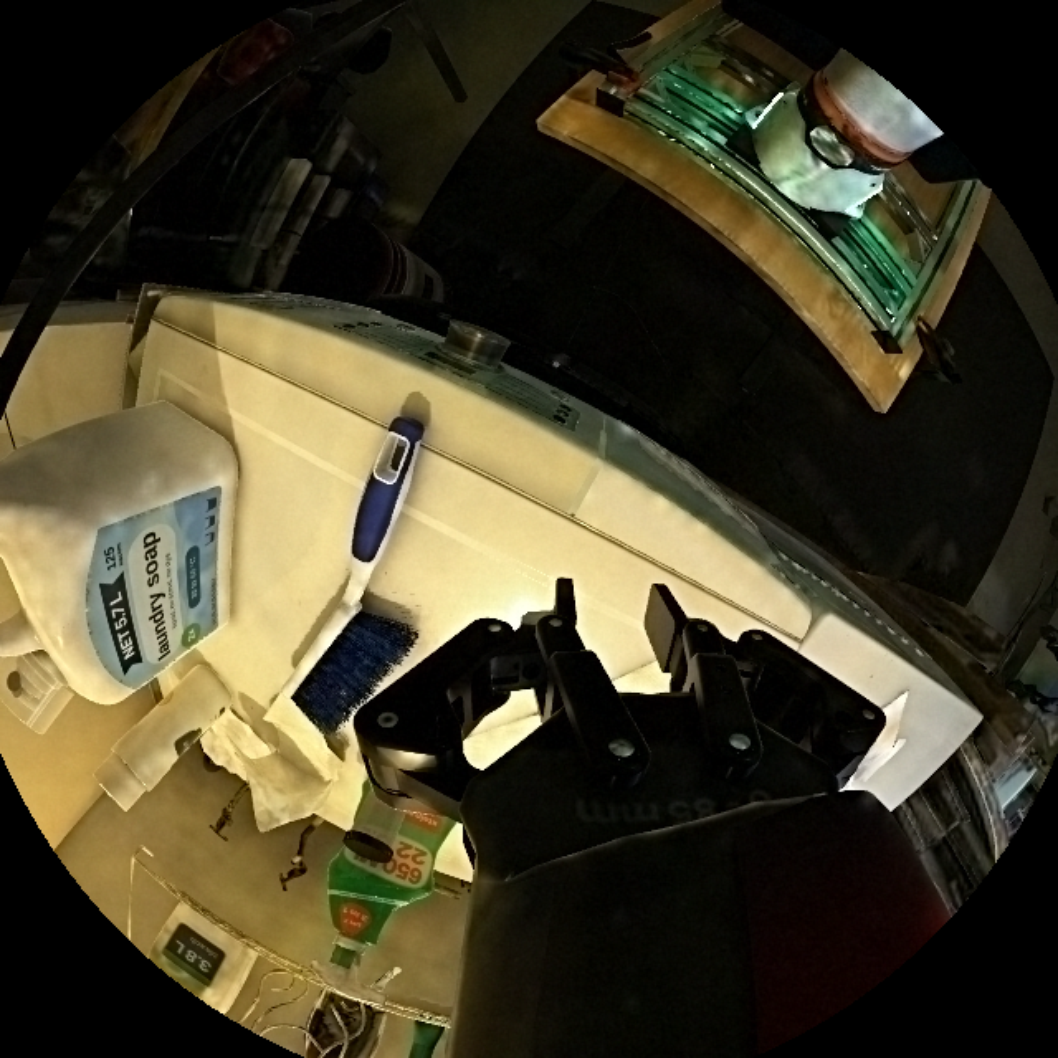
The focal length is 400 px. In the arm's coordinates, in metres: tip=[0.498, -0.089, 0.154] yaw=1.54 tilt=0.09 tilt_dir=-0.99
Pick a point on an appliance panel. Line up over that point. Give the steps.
Appliance panel: at (744, 572)
Going straight down, the gripper lands at: (600, 532)
Gap right in the image ≈ 0.105 m
Gap up in the image ≈ -0.019 m
Image right, in the arm's axes = (cos(yaw), sin(yaw)) = (cos(1.54), sin(1.54)) = (0.031, 1.000)
Image up, in the arm's axes = (-sin(yaw), cos(yaw)) = (-1.000, 0.031)
Move = gap right × image right + gap up × image up = 0.105 × (0.031, 1.000) + (-0.019) × (-1.000, 0.031) = (0.022, 0.104) m
New position = tip + move = (0.498, -0.089) + (0.022, 0.104) = (0.520, 0.015) m
Length of the move = √(0.022² + 0.104²) = 0.106 m
Lined up already (within 0.02 m)? 0.106 ≥ 0.02, so no
